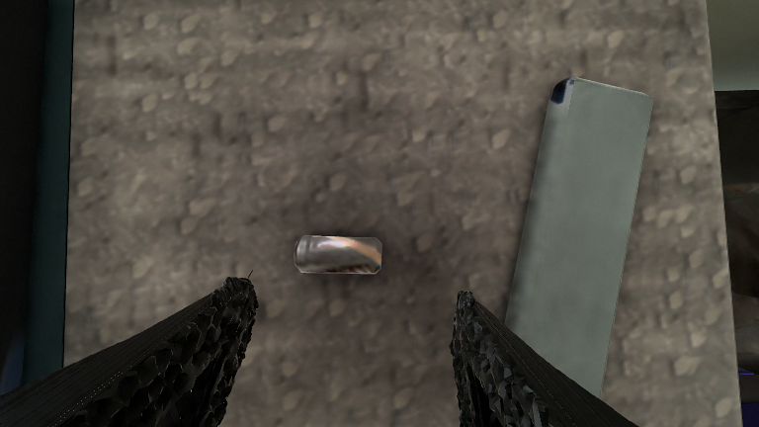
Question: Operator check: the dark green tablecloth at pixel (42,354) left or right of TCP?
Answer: Left, I think.

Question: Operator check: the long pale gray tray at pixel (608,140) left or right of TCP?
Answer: Right, I think.

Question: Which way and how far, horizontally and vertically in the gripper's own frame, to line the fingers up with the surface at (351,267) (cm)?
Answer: Shift 0.5 cm to the left and 1.6 cm down.

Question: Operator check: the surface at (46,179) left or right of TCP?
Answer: Left, I think.

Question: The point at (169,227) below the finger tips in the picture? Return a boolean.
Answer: False.

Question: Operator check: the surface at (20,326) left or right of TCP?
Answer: Left, I think.

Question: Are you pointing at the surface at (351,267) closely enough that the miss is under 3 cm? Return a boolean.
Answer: True

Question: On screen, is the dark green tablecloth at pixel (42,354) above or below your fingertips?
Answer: The dark green tablecloth at pixel (42,354) appears below the fingertips in the shot.

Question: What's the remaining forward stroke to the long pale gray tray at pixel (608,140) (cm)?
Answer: 7.1 cm in the pointing direction.

